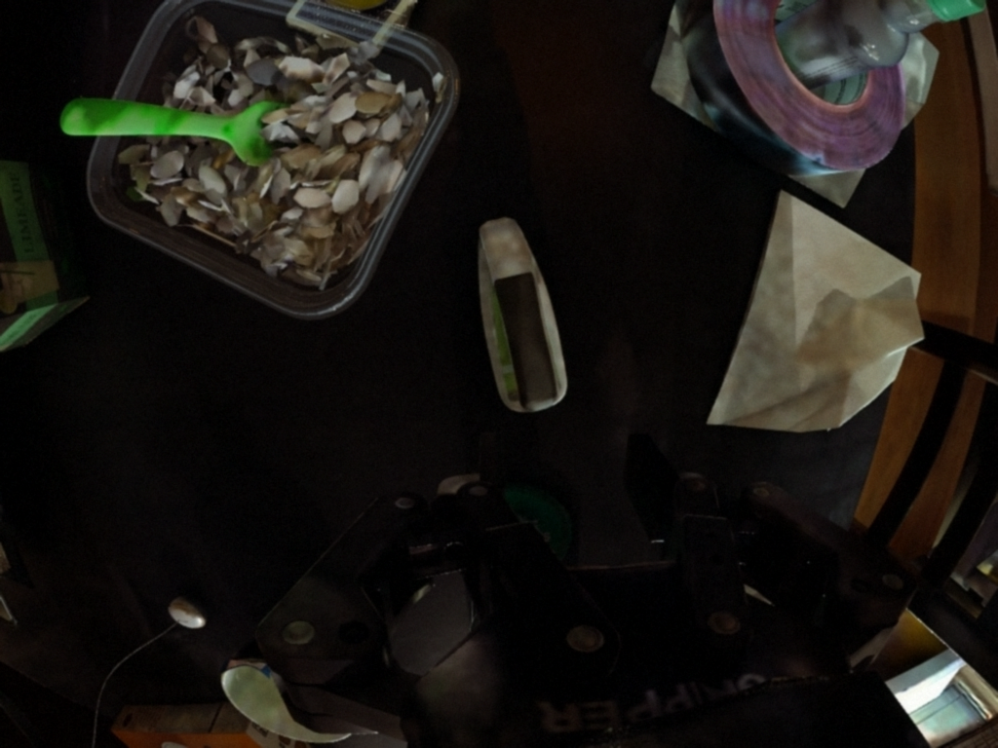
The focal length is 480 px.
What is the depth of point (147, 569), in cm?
32.4
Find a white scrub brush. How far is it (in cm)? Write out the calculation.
Location: (528, 380)
Opposite edges: (496, 220), (538, 409)
Span in pixels = sqrt((538 - 496)^2 + (409 - 220)^2) = 194 px
Actual span: about 9.5 cm
Depth = focal length * actual span / span in pixels = 480 * 9.5 / 194 = 23.5 cm
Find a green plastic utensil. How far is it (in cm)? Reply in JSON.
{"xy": [154, 119], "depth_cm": 17.4}
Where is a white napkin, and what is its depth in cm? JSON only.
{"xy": [826, 308], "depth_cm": 27.2}
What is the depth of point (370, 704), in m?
0.07
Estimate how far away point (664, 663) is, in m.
0.07
